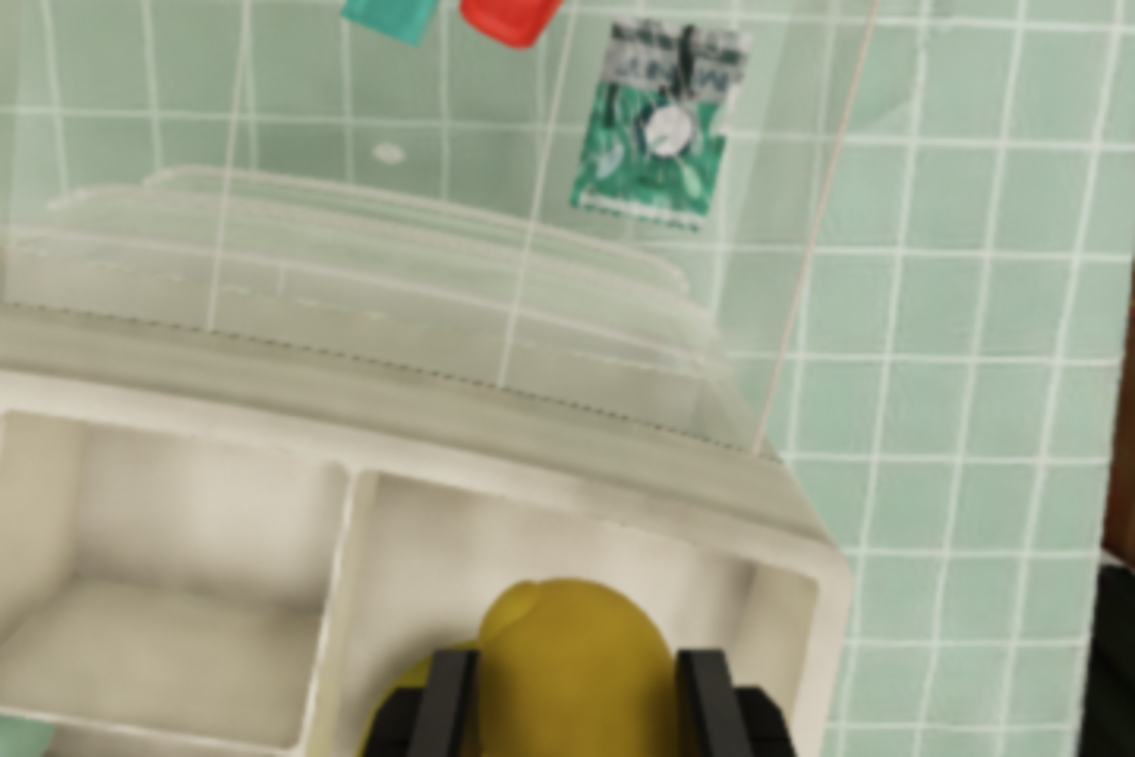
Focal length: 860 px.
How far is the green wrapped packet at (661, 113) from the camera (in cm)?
21.3
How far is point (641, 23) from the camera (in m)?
0.212
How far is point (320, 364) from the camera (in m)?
0.168
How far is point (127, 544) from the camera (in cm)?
17.8
